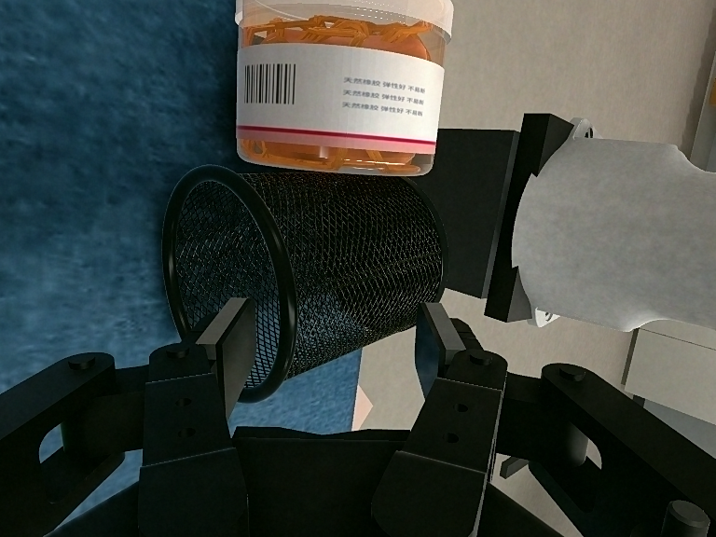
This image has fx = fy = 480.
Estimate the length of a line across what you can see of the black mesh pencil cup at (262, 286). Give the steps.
Actual span ≈ 12.3 cm
Opposite edges: (164, 280), (441, 297)
Apparent span = √((441 − 164)² + (297 − 280)²) = 278 px
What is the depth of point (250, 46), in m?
0.175
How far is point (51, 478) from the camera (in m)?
0.097
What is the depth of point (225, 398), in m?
0.120
